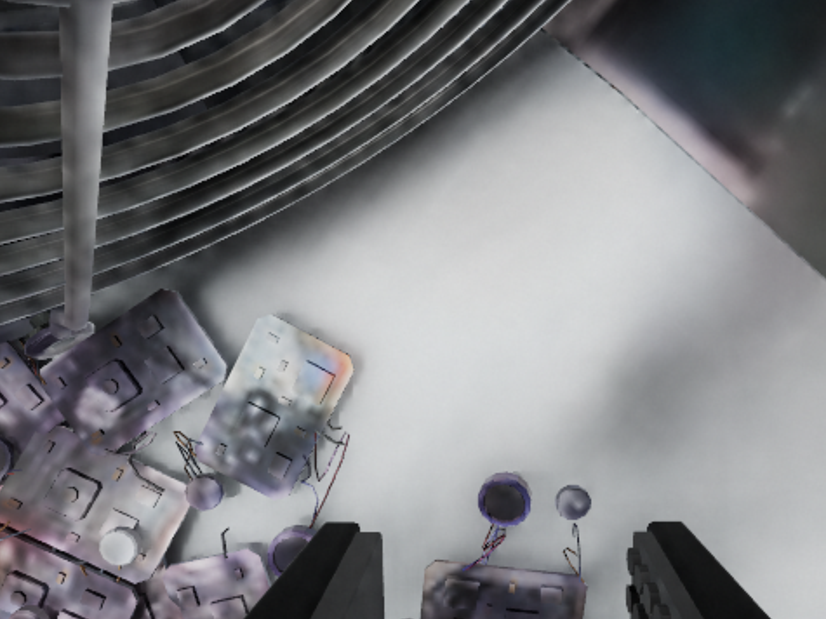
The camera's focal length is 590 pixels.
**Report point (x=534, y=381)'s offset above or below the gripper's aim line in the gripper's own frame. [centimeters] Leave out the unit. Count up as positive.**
2.5

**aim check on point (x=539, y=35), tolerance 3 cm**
No.

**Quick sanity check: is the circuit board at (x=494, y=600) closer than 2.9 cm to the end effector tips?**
Yes.

